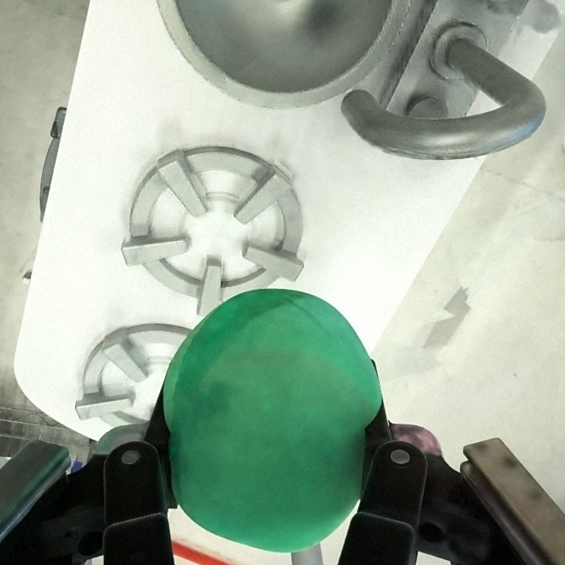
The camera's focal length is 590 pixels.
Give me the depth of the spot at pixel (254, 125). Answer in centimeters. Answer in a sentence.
Along the camera's viewing axis, the spot at pixel (254, 125) is 41.5 centimeters out.
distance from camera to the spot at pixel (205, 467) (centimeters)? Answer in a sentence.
The spot at pixel (205, 467) lies at roughly 13.8 centimeters from the camera.
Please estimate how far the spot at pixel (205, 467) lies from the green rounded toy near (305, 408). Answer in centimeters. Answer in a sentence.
As the crow flies, the spot at pixel (205, 467) to the green rounded toy near (305, 408) is 2.7 centimeters.
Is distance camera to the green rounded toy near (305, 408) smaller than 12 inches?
Yes
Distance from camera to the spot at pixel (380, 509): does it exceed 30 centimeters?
No
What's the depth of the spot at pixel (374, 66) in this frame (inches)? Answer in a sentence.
From where the picture was taken, the spot at pixel (374, 66) is about 15.5 inches away.
